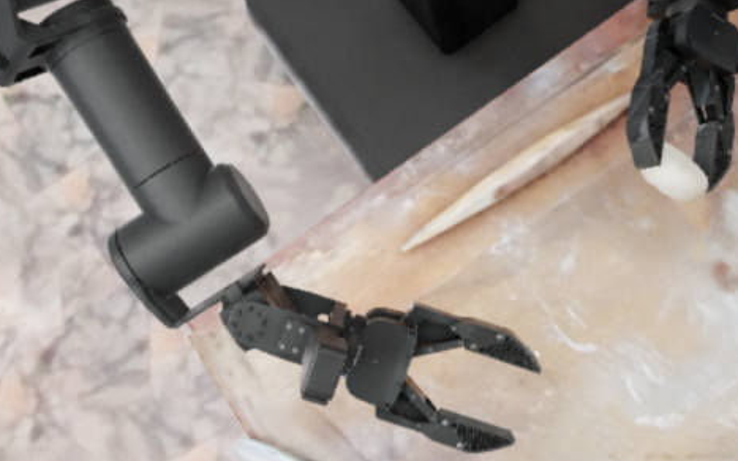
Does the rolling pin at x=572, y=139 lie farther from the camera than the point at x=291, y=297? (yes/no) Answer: yes
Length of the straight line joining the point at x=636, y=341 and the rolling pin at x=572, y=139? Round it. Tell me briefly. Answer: The distance from the point at x=636, y=341 to the rolling pin at x=572, y=139 is 23 cm.
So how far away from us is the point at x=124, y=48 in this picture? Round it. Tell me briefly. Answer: The camera sees the point at x=124, y=48 at a depth of 84 cm.
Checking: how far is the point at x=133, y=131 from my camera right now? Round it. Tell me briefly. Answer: The point at x=133, y=131 has a depth from the camera of 82 cm.
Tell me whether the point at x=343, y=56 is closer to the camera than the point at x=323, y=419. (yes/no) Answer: no
